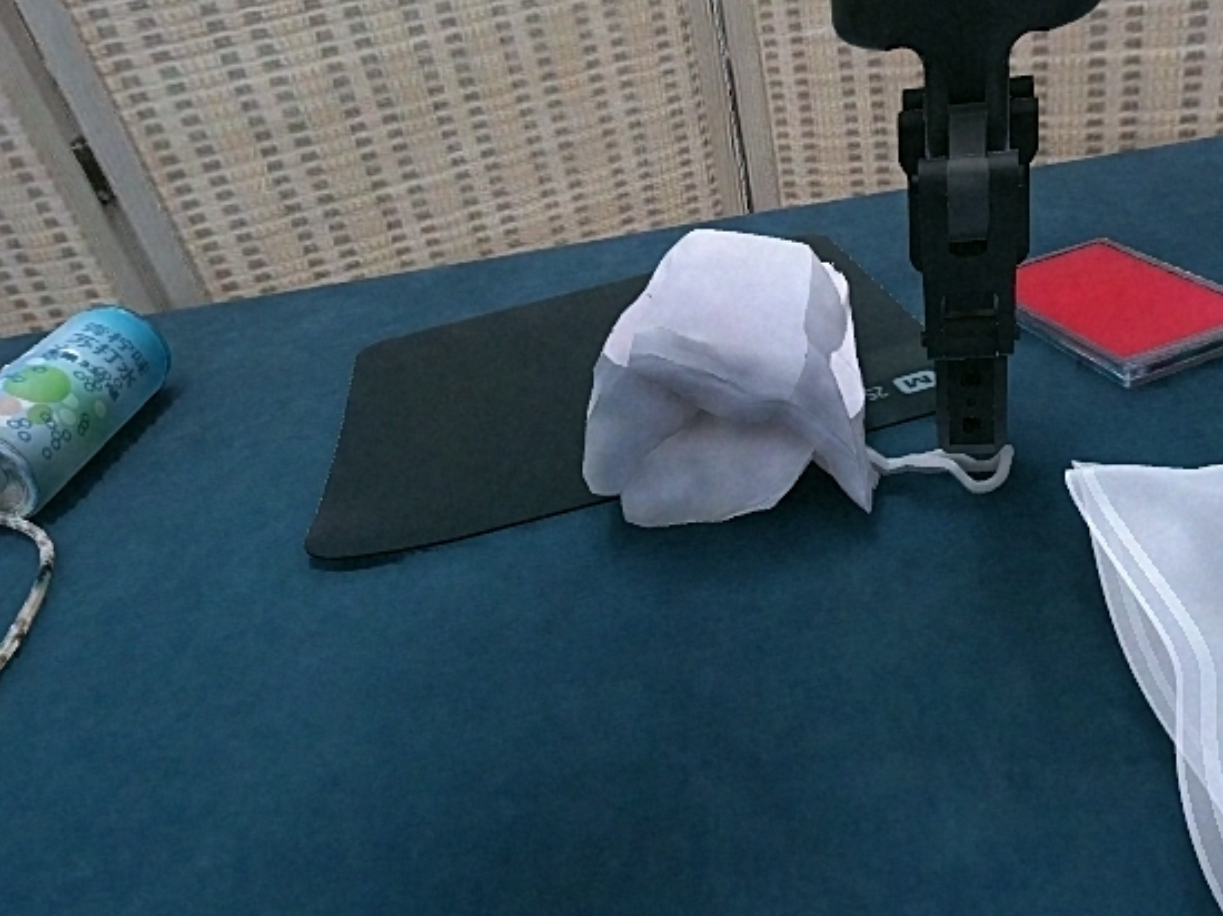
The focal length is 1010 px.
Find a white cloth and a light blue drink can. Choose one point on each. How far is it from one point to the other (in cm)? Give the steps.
White cloth: pixel (714, 367), depth ≈ 34.4 cm
Light blue drink can: pixel (96, 370), depth ≈ 52.9 cm
Difference in the image plane ≈ 33.1 cm
Depth difference = 52.9 − 34.4 = 18.5 cm
Straight-line distance = √(difference in the image plane² + depth difference²) = √(33.1² + 18.5²) = 37.9 cm
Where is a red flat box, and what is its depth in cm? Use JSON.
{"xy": [1106, 290], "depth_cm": 47.7}
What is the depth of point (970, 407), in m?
0.313
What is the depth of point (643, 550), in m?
0.382
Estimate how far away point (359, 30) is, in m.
0.733
